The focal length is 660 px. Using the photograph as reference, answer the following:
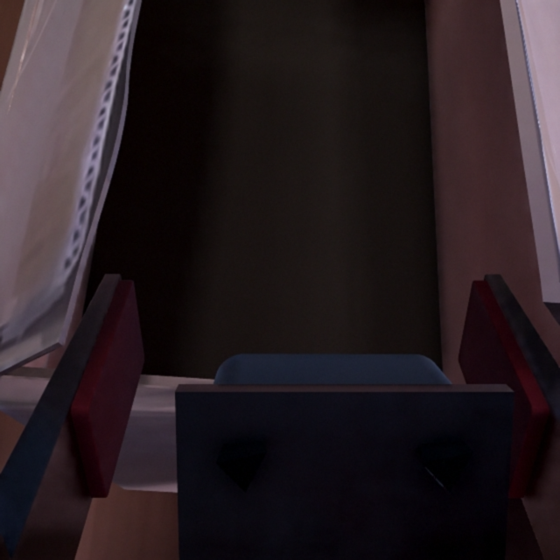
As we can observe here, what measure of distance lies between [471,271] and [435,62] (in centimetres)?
13.7

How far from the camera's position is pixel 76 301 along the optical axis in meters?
0.280

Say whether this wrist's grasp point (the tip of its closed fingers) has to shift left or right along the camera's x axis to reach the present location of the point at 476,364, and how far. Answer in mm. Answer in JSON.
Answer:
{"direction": "right", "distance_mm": 38}

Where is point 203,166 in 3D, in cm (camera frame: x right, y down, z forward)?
(-3.8, -5.6, 32.3)

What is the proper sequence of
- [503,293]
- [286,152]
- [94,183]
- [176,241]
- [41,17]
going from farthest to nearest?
[286,152] → [176,241] → [41,17] → [503,293] → [94,183]

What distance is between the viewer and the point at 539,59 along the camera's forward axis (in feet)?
0.507

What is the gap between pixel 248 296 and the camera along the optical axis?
0.983ft

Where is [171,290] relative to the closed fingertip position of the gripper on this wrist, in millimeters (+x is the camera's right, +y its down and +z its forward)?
(-54, -5, 145)

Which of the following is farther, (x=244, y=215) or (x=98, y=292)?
(x=244, y=215)

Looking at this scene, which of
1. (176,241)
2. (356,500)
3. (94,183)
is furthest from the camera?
(176,241)

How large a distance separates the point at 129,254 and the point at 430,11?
21.5cm

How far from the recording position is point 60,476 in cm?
10.7

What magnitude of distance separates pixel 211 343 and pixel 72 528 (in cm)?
17.8

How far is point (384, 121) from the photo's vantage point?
0.343 metres

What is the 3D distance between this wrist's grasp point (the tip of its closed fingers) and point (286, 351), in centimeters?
14.0

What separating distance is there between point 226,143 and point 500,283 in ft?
0.695

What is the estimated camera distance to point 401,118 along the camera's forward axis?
0.345 metres

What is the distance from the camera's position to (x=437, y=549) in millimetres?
54

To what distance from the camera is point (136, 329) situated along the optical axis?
0.149 m

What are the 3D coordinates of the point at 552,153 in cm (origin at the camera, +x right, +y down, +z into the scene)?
(5.5, -2.5, 13.2)

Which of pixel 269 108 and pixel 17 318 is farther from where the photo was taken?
pixel 269 108

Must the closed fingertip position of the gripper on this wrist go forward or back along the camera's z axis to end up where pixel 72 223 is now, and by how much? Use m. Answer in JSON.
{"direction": "back", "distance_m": 0.044}

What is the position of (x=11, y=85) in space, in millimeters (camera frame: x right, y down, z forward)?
(-81, -59, 199)

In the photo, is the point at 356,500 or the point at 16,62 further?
the point at 16,62

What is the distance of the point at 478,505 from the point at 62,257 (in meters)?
0.079

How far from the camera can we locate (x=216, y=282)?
30.1cm

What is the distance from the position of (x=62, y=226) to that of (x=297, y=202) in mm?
215
